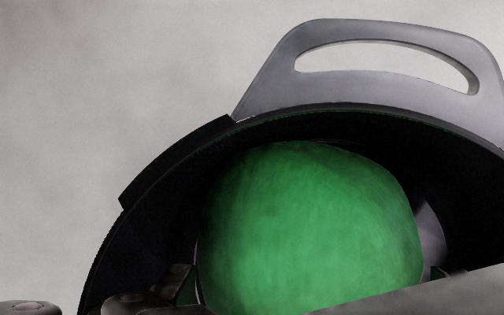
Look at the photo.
* **point (x=268, y=0) forward offset from the fingertips along the approach axis:** 5 cm
* **sideways offset of point (x=268, y=0) from fingertips:** 1 cm to the left
* **gripper lateral delta to point (x=113, y=54):** 7 cm to the left
